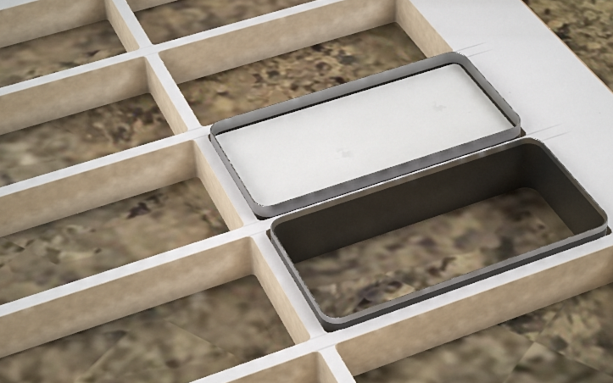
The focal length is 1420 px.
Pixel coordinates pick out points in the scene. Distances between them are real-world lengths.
**Question:** Distance of the spot at (x=237, y=133) relative to the spot at (x=465, y=97)?
**Answer:** 3.4 in

**Question:** What depth does the camera see the spot at (x=558, y=135) at?
**Answer:** 20.1 in

**Question:** How far back from the lens is the spot at (x=237, y=133)?
**Answer:** 20.5 in

**Question:** At what distance from the camera does the spot at (x=264, y=224) appear?
**Answer:** 19.0 in

**Question:** Could you figure out which of the spot at (x=505, y=53) and the spot at (x=461, y=335) is farther away?
**Answer:** The spot at (x=505, y=53)

**Question:** Tell me the distance from the viewpoint to the spot at (x=465, y=97).
**Answer:** 20.9 in

**Question:** Please estimate how far the spot at (x=558, y=135) lies from the spot at (x=461, y=335).
**Answer:** 3.6 in

**Question:** The spot at (x=505, y=53) and the spot at (x=264, y=224): distance?
**Answer:** 5.1 in

